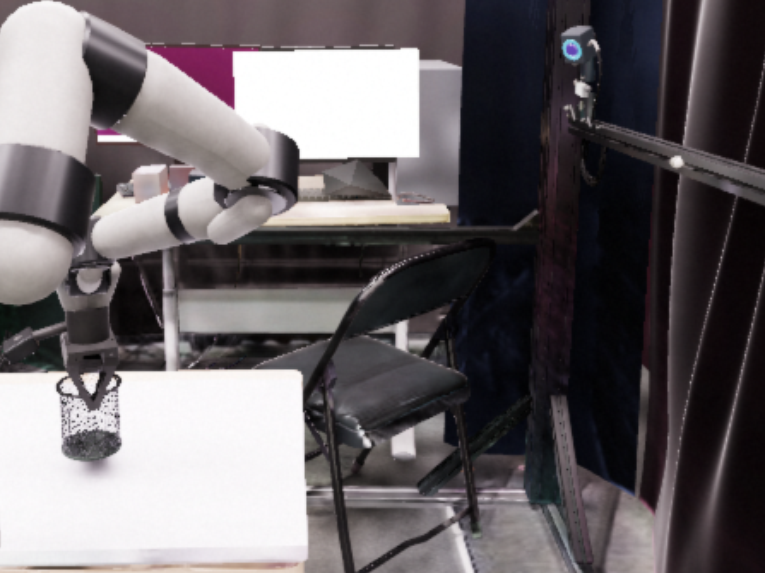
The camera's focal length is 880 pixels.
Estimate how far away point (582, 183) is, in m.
2.199
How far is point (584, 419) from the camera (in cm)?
233.6
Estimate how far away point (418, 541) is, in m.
2.003
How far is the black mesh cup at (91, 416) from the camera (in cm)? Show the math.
Actual size ≈ 8.0 cm
Edges: (60, 418), (119, 416)
Apparent size = √((119 − 60)² + (418 − 416)²) = 59 px
Depth = focal length × actual size / apparent size = 880 × 8.0 / 59 = 119.3 cm
